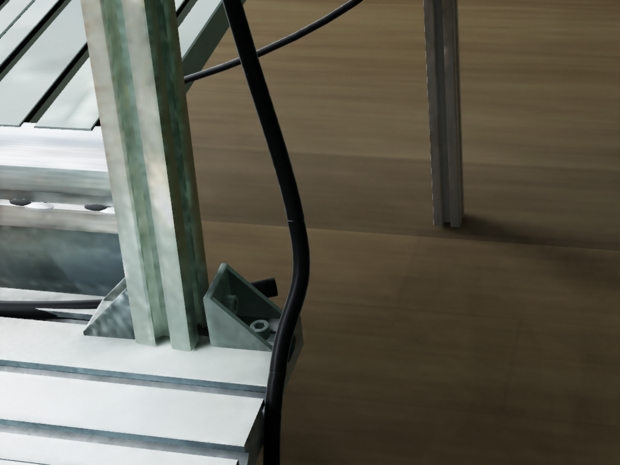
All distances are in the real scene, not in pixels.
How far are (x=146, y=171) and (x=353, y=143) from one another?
5.413 feet

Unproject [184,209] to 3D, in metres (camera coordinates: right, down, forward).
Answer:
(-0.059, -0.011, 0.637)

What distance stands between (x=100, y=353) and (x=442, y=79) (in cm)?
129.6

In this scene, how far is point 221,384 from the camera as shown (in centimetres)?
63.8

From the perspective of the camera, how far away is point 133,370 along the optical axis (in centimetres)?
64.9

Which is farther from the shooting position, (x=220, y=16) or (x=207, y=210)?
(x=207, y=210)

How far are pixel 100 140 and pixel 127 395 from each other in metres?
0.136

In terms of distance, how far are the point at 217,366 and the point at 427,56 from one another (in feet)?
4.185

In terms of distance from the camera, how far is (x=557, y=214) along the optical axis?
2022 mm

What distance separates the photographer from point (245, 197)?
213.6 centimetres

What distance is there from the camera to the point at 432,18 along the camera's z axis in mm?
1834

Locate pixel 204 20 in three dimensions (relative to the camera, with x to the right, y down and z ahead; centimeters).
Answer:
(-6.1, -12.3, 79.2)

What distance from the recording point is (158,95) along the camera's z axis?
1.900ft

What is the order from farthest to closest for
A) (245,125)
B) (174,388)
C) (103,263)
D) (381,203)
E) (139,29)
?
(245,125) → (381,203) → (103,263) → (174,388) → (139,29)

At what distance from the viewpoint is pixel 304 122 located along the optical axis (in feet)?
7.594

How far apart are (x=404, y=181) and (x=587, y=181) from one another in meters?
0.280

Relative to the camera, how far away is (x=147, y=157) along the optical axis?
598 millimetres

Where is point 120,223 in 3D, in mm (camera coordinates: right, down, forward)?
(-86, -4, 624)

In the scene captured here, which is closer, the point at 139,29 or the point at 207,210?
the point at 139,29

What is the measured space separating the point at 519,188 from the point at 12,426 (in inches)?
60.23

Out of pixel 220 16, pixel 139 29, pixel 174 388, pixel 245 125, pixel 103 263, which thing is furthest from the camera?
pixel 245 125

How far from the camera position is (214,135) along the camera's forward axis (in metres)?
2.307

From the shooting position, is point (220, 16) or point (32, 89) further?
point (220, 16)
